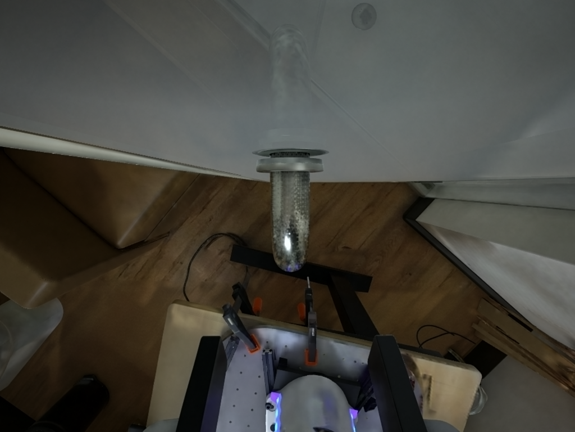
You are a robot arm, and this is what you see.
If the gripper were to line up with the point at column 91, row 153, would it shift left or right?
The point at column 91, row 153 lies to the gripper's left.
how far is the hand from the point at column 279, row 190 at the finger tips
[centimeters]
The straight-line distance between the gripper tips and the point at column 279, row 190 is 6.3 centimeters.
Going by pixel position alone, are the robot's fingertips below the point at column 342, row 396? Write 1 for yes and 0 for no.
0.
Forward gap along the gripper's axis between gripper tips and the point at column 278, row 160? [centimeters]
For the fingertips to be even with the point at column 278, row 160, the arm must advance 4.0 centimeters.
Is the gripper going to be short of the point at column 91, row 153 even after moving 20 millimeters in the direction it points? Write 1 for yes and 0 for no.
1
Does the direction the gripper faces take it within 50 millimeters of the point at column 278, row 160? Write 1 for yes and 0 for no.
0
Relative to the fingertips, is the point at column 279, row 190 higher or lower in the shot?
The point at column 279, row 190 is higher in the shot.
